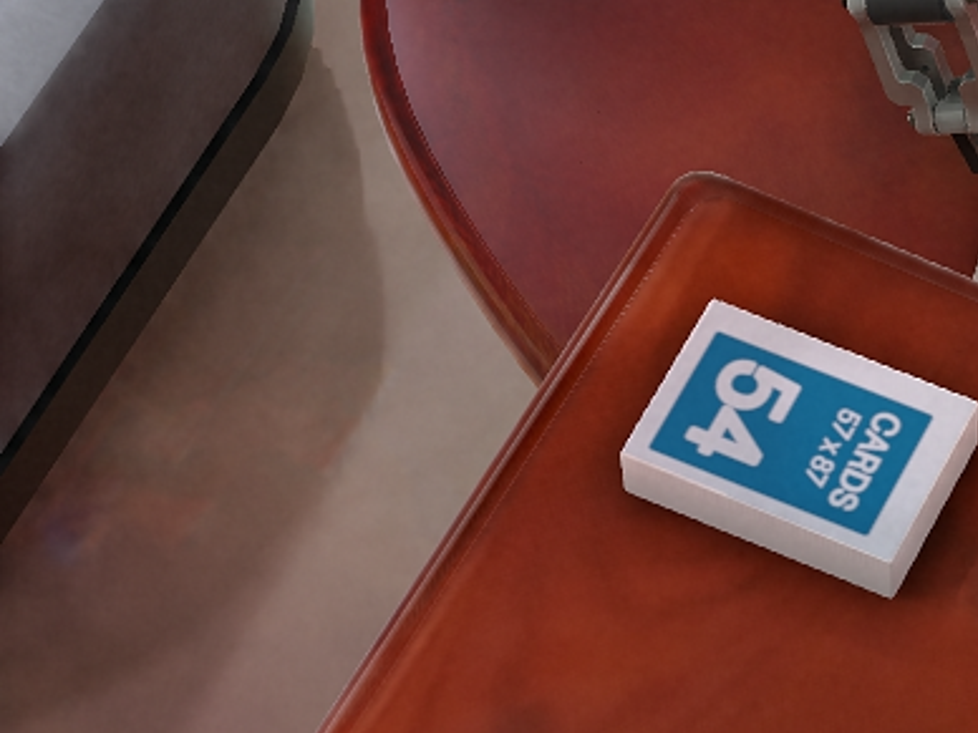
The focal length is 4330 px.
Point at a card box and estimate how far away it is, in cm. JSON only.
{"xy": [888, 452], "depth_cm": 111.0}
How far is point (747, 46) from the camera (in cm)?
137.8
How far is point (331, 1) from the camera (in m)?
2.254
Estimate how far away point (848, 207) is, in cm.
134.4
